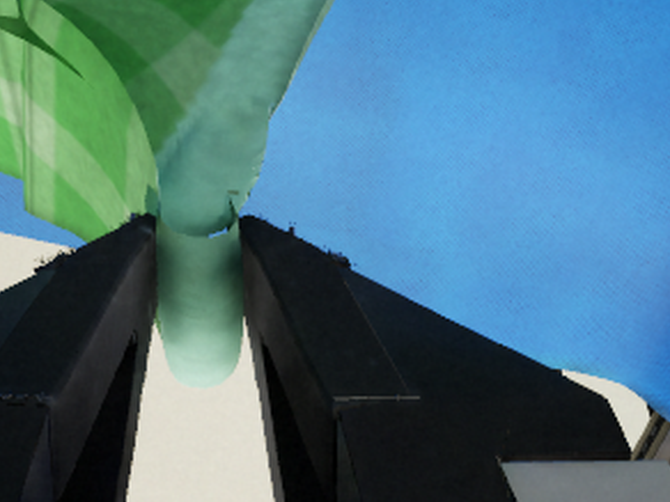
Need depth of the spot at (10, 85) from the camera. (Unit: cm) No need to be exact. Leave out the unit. 20
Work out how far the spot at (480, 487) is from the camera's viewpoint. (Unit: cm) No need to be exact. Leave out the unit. 8
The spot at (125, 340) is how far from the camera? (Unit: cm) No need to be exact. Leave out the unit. 12
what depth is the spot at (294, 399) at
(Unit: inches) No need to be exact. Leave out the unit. 4
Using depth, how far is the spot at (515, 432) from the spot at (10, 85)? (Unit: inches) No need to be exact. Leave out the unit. 6
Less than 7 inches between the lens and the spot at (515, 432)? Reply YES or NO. YES
